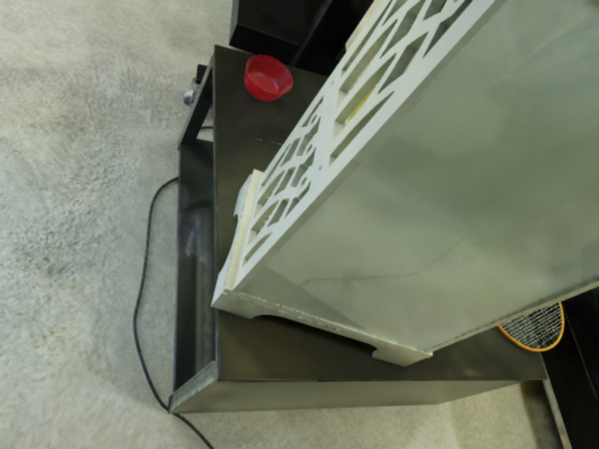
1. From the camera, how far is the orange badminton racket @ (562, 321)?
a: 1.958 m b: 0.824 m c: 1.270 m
c
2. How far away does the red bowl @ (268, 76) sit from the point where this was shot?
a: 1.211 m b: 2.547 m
a
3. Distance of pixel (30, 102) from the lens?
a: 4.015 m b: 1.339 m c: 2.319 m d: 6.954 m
b
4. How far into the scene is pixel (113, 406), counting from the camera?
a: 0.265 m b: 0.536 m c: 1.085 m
c
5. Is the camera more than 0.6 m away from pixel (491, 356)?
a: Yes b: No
a
